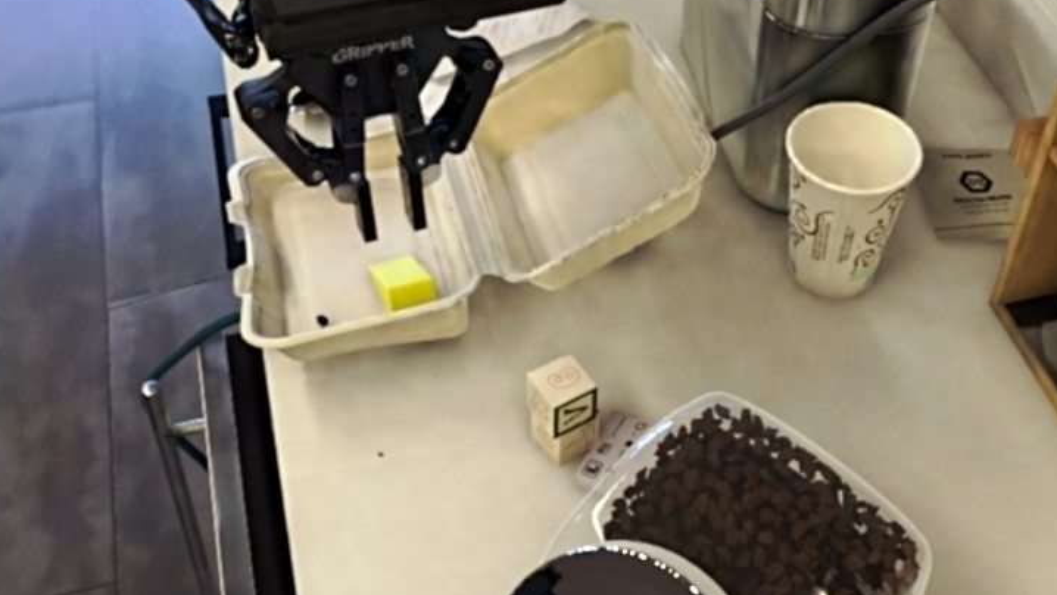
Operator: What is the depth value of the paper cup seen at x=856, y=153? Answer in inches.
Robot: 37.9 in
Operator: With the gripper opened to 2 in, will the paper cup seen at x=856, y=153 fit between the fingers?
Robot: No
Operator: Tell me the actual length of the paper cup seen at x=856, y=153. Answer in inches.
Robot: 5.2 in
